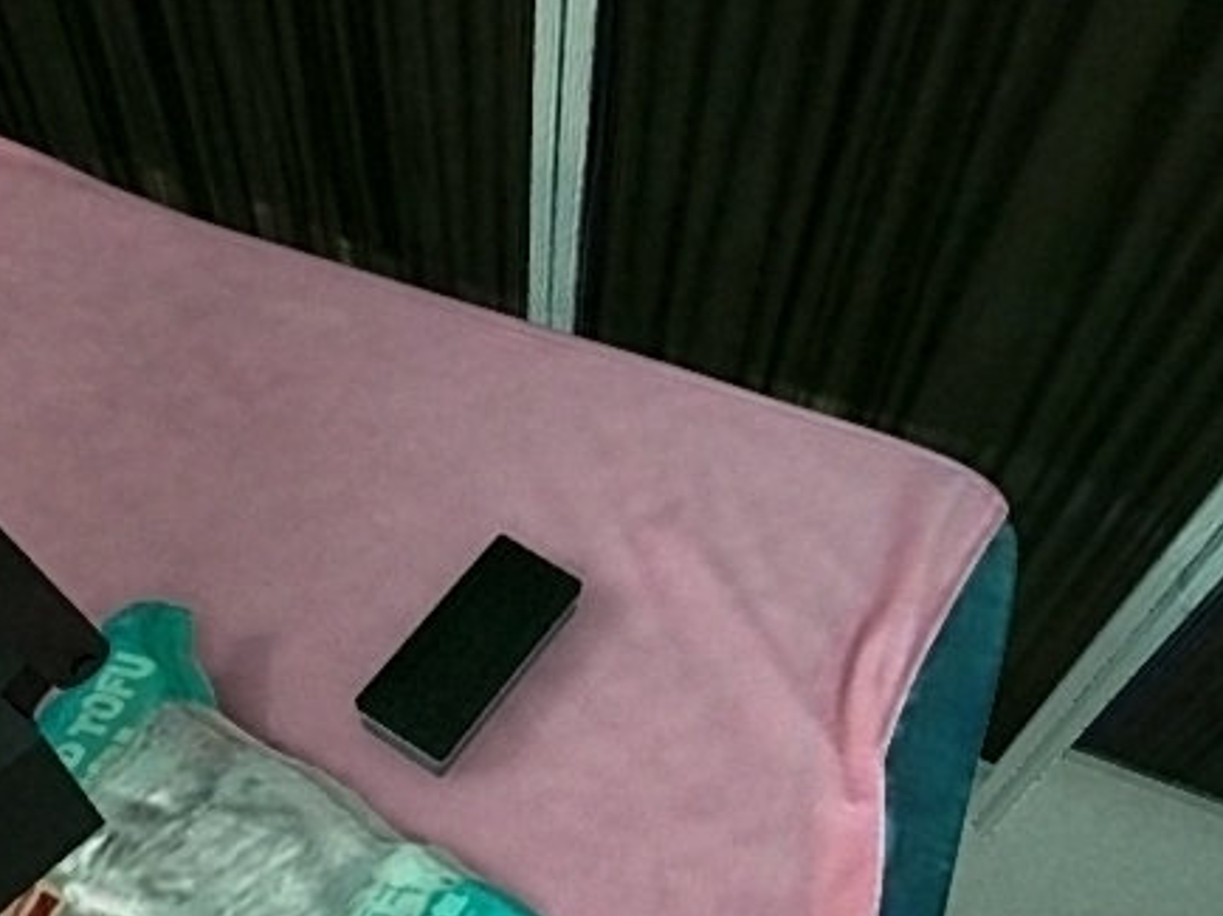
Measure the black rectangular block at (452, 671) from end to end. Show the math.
Actual size ~ 11.4 cm
Endpoints: (392, 747), (544, 558)
Size in the image = sqrt((544 - 392)**2 + (747 - 558)**2) = 243 px
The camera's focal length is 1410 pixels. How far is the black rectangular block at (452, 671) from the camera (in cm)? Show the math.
Depth = focal length * actual size / size in the image = 1410 * 11.4 / 243 = 66.1 cm
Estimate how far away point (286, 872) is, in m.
0.584
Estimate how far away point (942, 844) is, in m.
0.676
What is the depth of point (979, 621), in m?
0.738
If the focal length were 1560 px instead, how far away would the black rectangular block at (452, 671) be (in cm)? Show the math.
Depth = focal length * actual size / size in the image = 1560 * 11.4 / 243 = 73.2 cm
